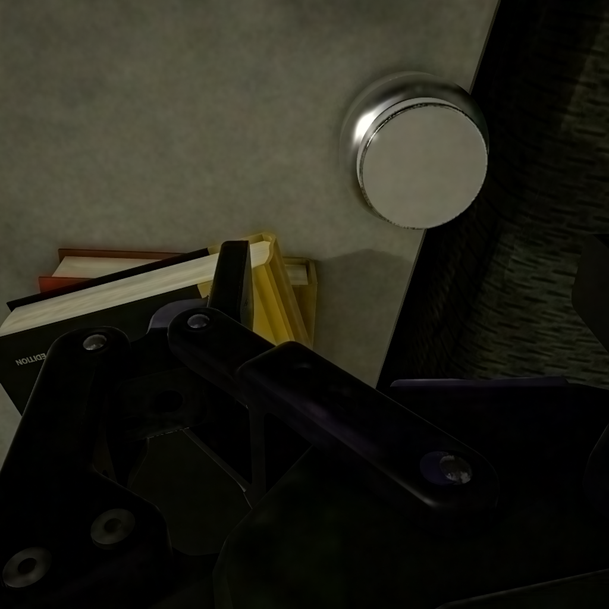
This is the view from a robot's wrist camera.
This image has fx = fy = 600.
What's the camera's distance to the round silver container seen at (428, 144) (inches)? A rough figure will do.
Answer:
About 11 inches.
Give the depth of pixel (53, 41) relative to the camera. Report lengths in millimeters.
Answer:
Roughly 321 millimeters.
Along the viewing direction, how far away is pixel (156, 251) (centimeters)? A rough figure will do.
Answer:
It's roughly 38 centimeters from the lens.
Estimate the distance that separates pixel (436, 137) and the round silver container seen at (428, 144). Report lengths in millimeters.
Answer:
Looks like 5 millimeters.
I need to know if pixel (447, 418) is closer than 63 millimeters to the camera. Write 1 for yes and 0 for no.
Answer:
0
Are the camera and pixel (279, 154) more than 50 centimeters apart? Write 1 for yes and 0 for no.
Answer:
0
